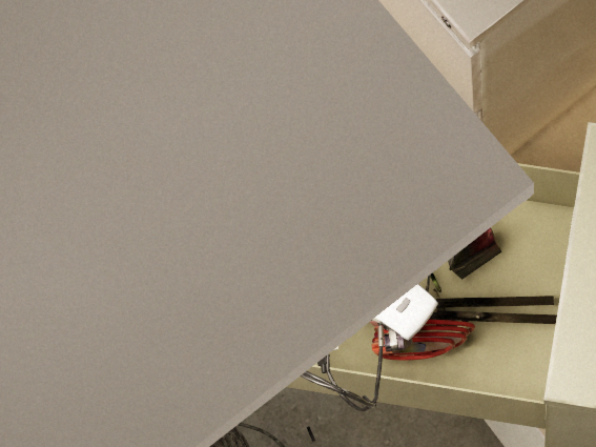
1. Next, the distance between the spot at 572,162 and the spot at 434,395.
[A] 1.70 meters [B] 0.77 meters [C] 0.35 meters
[B]
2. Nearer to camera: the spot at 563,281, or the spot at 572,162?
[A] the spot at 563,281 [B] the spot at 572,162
[A]
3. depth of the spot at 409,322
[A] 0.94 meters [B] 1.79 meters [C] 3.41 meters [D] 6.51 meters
[C]
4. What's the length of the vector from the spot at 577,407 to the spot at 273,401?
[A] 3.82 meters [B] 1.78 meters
[B]
